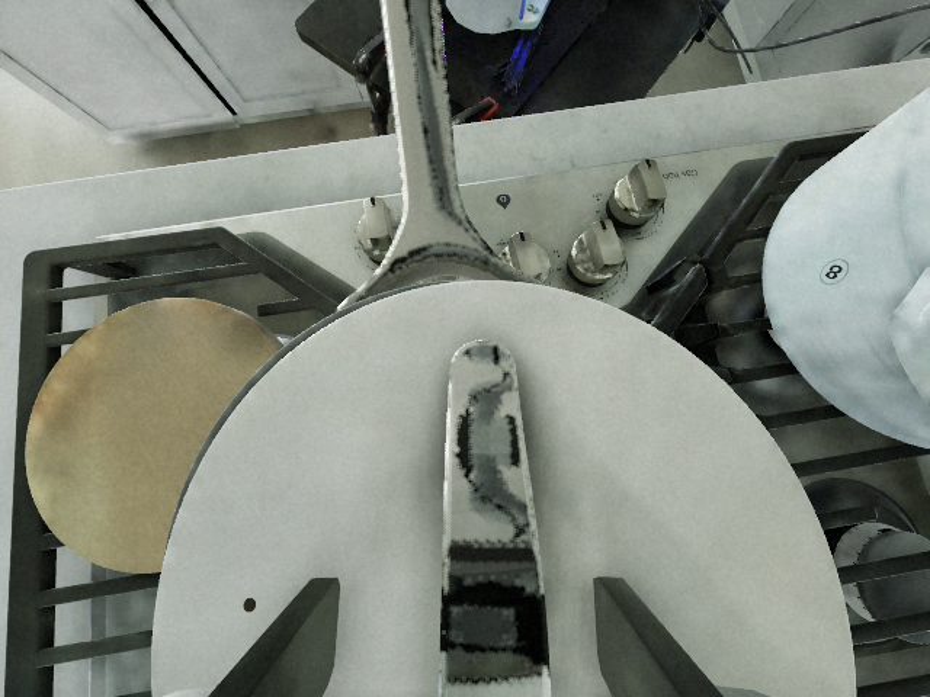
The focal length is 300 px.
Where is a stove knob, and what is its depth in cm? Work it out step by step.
Location: (628, 201)
Edges: (624, 177), (658, 211)
Apparent size = sqrt((658 - 624)^2 + (211 - 177)^2) = 48 px
Actual size: about 4.1 cm
Depth = focal length * actual size / apparent size = 300 * 4.1 / 48 = 25.6 cm
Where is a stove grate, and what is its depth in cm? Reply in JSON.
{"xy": [37, 542], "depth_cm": 20.2}
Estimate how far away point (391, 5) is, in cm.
12.0
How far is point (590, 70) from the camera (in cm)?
53.2
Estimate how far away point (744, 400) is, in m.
0.28
